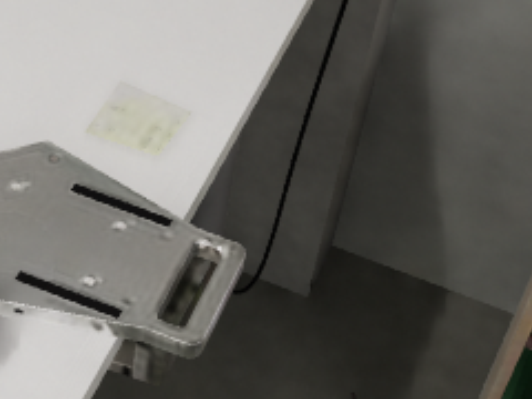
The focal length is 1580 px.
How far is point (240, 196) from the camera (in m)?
2.238
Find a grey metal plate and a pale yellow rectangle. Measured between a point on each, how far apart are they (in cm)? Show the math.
Grey metal plate: at (38, 198), depth ~ 140.3 cm
Pale yellow rectangle: at (116, 118), depth ~ 150.2 cm
Gap in the image plane ~ 9.8 cm
Depth gap = 150.2 - 140.3 = 9.9 cm
Distance = sqrt(gap in the image plane**2 + depth gap**2) = sqrt(9.8**2 + 9.9**2) = 13.9 cm
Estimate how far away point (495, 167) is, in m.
2.198
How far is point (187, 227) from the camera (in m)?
1.418
